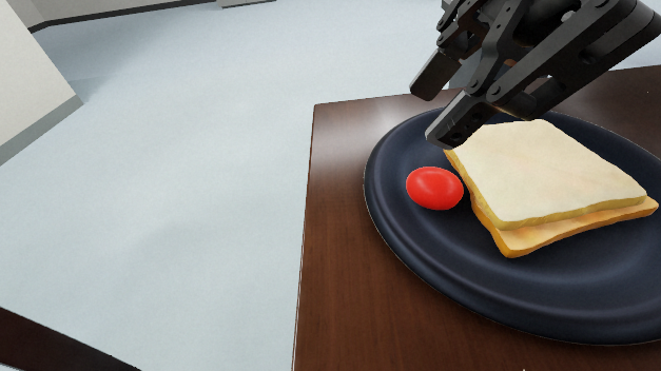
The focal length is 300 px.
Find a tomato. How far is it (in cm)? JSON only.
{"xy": [423, 188], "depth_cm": 25.3}
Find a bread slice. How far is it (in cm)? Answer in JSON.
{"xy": [519, 242], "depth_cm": 21.7}
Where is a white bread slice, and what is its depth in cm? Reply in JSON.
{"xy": [505, 157], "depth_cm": 26.3}
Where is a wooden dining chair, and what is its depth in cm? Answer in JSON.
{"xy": [70, 366], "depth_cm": 26.3}
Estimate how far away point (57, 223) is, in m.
1.426
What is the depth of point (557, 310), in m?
0.185
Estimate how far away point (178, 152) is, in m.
1.737
